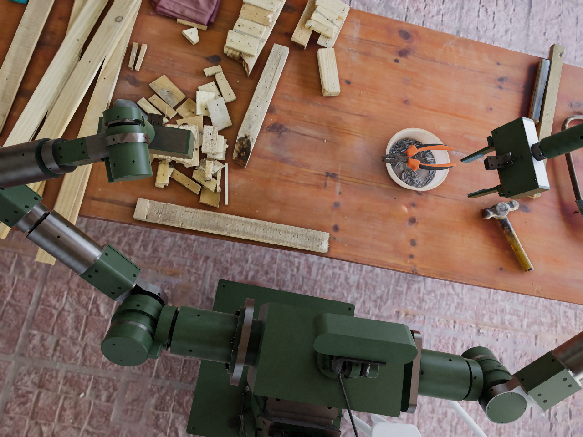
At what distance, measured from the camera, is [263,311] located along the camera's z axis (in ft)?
2.770

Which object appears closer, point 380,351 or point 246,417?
point 380,351

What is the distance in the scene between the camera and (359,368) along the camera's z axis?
627 mm

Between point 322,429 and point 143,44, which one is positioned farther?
point 143,44

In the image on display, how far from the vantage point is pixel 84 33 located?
1.039 metres

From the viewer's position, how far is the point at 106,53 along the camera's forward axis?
1.033m

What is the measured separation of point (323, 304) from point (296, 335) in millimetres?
786

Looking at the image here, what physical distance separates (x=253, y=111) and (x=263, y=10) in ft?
0.991

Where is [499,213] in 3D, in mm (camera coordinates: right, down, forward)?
(548, -13, 1093)

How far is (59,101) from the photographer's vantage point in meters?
0.981

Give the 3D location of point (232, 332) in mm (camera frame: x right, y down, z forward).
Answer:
(-112, 217, 784)

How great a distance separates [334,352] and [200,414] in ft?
3.162

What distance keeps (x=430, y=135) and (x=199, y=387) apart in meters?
1.079

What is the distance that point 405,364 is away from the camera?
82.2 cm

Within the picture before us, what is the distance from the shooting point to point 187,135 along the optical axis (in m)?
0.724

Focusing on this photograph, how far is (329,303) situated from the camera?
60.20 inches

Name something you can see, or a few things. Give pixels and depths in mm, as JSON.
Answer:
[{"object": "long wooden slat", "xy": [82, 80], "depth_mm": 998}, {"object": "wooden block", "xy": [252, 24], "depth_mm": 1116}]

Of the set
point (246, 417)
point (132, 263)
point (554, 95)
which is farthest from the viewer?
point (246, 417)
